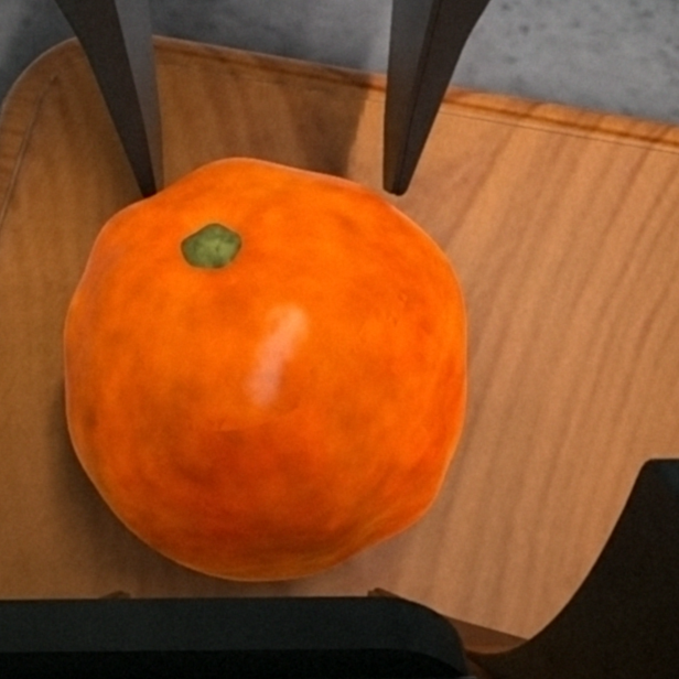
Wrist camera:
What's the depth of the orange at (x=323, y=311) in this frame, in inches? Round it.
I'd estimate 5in.
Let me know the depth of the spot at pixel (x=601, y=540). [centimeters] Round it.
19cm.
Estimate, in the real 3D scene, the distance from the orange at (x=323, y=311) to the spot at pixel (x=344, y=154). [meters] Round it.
Roughly 0.10m.
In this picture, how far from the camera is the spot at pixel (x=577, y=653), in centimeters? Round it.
Close to 6cm.
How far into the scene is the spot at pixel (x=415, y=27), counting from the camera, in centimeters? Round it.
Around 13cm.
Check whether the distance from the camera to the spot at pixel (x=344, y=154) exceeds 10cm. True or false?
true
